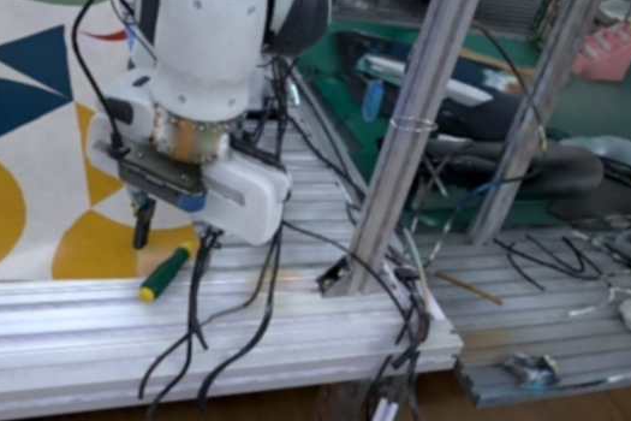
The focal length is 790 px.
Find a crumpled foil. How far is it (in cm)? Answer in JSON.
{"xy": [524, 367], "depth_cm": 89.8}
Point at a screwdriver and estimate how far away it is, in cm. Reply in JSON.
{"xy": [156, 278], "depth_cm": 79.3}
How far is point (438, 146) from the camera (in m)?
1.119
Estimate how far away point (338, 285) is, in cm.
86.5
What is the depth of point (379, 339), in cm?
85.1
